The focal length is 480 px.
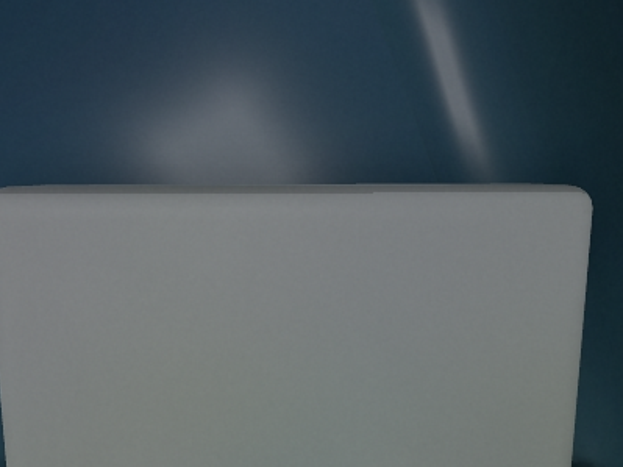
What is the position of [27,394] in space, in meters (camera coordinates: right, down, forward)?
(-0.038, 0.021, 0.062)

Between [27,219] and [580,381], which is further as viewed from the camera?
[580,381]

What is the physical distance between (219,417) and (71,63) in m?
0.063

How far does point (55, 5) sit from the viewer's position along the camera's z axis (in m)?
0.079

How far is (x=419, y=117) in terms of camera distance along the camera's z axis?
0.084 metres

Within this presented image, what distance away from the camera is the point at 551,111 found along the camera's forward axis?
7.8cm

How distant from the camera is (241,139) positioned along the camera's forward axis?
8.2 centimetres

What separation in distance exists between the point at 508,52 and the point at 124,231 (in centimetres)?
6.5

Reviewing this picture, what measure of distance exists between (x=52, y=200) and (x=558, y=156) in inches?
2.97

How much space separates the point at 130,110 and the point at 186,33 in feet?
0.052

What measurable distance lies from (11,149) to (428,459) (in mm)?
83

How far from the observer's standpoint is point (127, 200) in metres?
0.060

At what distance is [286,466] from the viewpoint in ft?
0.213

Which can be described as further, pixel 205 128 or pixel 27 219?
pixel 205 128

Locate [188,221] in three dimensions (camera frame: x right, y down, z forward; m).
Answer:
(-0.016, -0.002, 0.060)

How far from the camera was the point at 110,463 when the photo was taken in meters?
0.064

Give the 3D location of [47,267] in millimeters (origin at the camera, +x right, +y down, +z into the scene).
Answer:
(-34, 4, 60)

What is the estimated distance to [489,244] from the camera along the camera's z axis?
0.205 ft

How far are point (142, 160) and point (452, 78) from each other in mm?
54

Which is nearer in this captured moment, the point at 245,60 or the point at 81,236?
the point at 81,236

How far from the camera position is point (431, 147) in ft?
0.276
